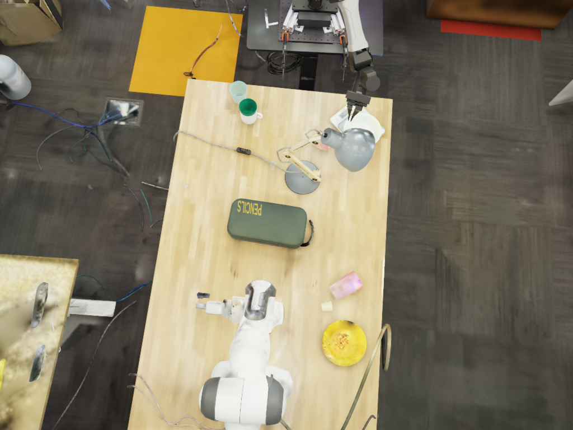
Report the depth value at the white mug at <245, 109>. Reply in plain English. 231 centimeters, roughly.
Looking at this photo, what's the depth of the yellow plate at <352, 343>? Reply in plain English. Depth: 206 centimeters.
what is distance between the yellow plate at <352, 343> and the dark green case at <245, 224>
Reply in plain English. Close to 62 centimeters.
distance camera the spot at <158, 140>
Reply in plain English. Estimated at 306 centimeters.
